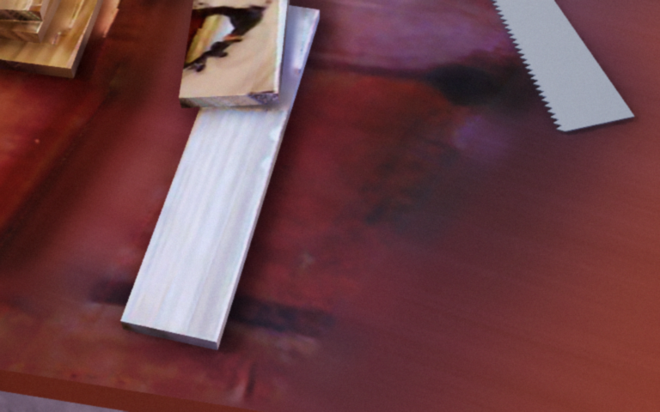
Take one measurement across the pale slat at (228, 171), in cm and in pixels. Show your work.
Actual size ≈ 4.5 cm
Endpoints: (181, 157), (268, 184)
Apparent size = √((268 − 181)² + (184 − 157)²) = 91 px
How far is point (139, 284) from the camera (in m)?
0.355
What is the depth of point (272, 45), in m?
0.435
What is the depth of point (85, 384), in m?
0.335
